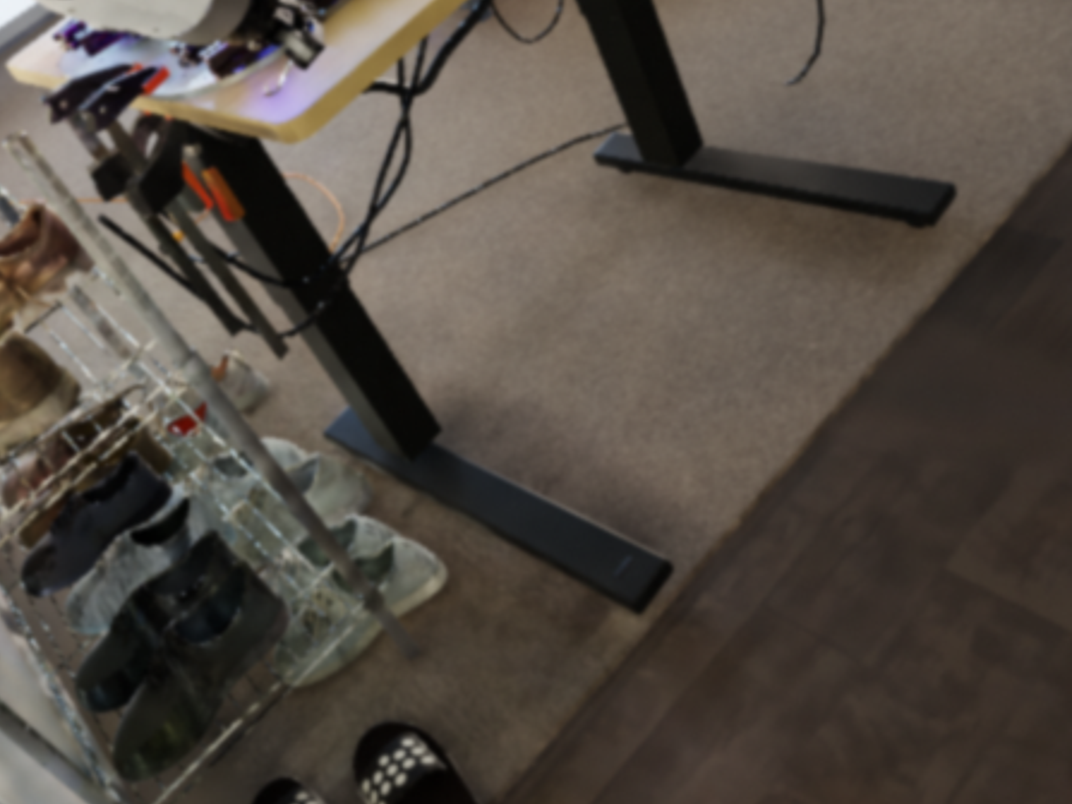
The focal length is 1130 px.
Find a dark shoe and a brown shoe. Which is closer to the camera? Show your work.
Dark shoe: pixel (154, 714), depth ≈ 136.5 cm
Brown shoe: pixel (5, 411), depth ≈ 120.6 cm
Depths: 120.6 < 136.5
Closer to the camera: brown shoe
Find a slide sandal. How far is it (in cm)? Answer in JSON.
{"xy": [387, 759], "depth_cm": 137.7}
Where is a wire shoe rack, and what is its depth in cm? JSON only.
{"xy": [193, 368], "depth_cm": 121.7}
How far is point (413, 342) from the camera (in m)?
2.082
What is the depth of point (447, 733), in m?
1.431
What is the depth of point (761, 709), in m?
1.295
